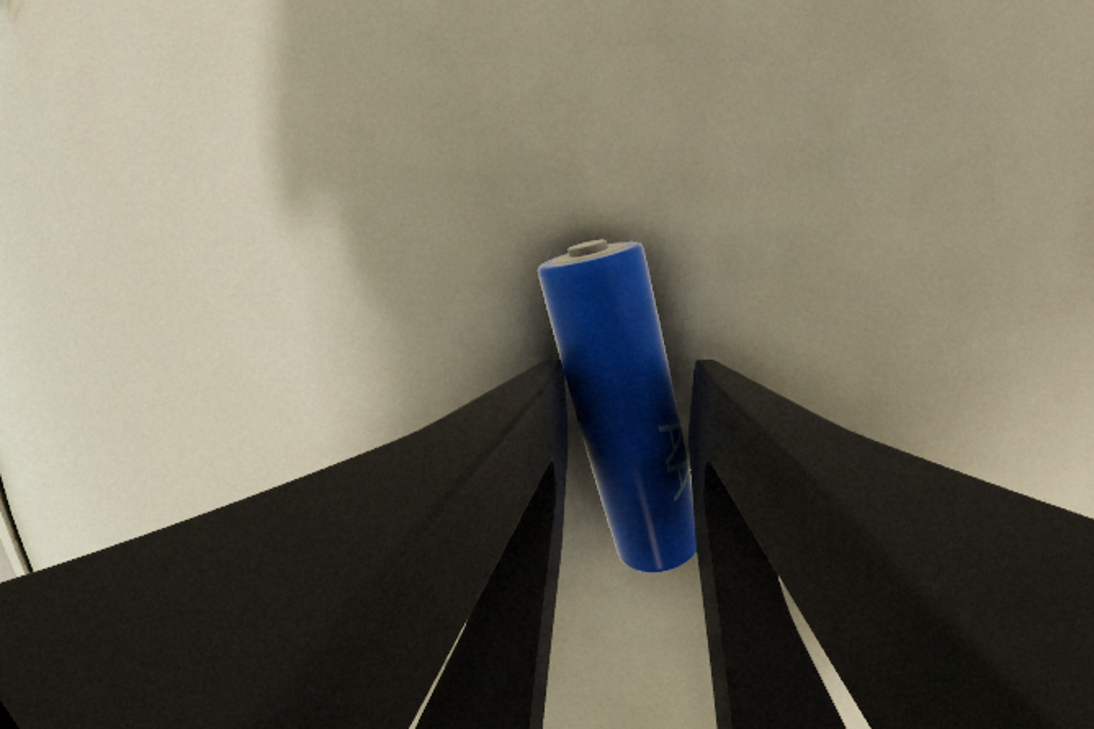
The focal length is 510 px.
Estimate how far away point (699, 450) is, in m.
0.064
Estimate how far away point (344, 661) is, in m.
0.014
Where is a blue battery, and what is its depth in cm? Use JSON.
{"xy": [625, 443], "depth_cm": 6.5}
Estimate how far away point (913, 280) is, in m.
0.073
